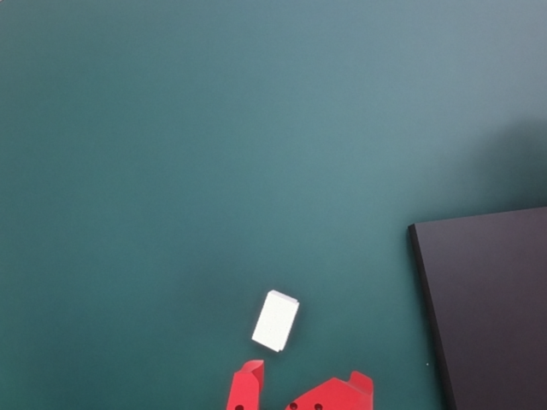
The white block: how wide? Use a full sentence.
A grasp on the white block requires a jaw opening of about 0.8 inches.

Camera distance of the white block? Use a full sentence.
Relative to the camera, the white block sits at a depth of 6.7 inches.

